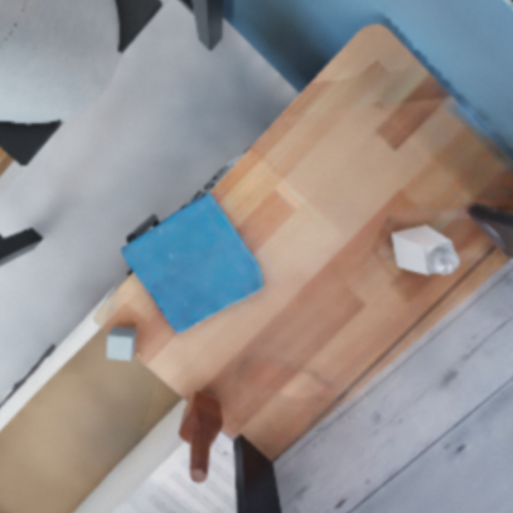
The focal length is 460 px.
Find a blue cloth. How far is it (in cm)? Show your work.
Location: (192, 284)
Edges: (163, 218), (222, 308)
Size in the image = sqrt((222 - 163)^2 + (308 - 218)^2) = 108 px
Actual size ≈ 10.6 cm
Depth = focal length * actual size / size in the image = 460 * 10.6 / 108 = 45.1 cm
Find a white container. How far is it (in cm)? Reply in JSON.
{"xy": [421, 247], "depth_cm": 39.4}
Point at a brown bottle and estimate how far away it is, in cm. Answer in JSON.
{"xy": [206, 423], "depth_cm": 42.8}
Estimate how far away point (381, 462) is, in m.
0.378
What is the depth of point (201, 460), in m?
0.385
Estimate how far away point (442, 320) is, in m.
0.458
